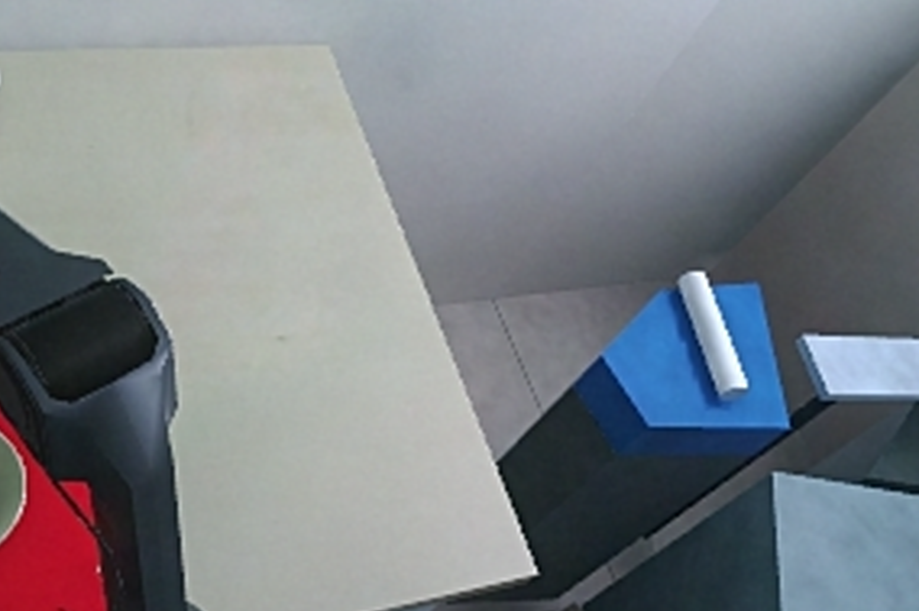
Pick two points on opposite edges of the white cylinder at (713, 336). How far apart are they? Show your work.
Real span ≈ 17.3 cm
Endpoints: (689, 272), (735, 396)
Span in pixels = sqrt((735 - 689)^2 + (396 - 272)^2) = 132 px
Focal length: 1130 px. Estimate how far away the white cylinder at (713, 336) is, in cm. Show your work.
Distance from the camera = focal length * real span / span in pixels = 1130 * 17.3 / 132 = 148.1 cm
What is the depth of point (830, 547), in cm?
144.3
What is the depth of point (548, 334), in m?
2.242
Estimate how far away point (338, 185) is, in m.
1.325
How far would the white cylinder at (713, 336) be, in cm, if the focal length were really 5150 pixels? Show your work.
Distance from the camera = focal length * real span / span in pixels = 5150 * 17.3 / 132 = 675.0 cm
